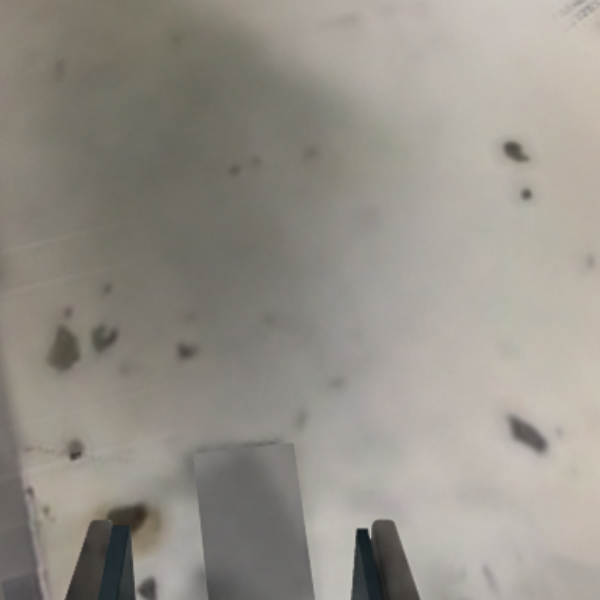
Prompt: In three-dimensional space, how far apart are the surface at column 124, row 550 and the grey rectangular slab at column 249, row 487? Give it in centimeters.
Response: 4 centimeters

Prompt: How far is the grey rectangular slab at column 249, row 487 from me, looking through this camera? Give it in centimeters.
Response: 18 centimeters

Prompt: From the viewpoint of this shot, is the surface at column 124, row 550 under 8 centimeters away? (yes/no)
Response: no

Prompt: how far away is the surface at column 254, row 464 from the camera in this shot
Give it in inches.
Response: 7 inches

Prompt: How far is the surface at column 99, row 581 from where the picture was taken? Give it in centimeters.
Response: 13 centimeters

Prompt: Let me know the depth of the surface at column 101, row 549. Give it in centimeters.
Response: 14 centimeters

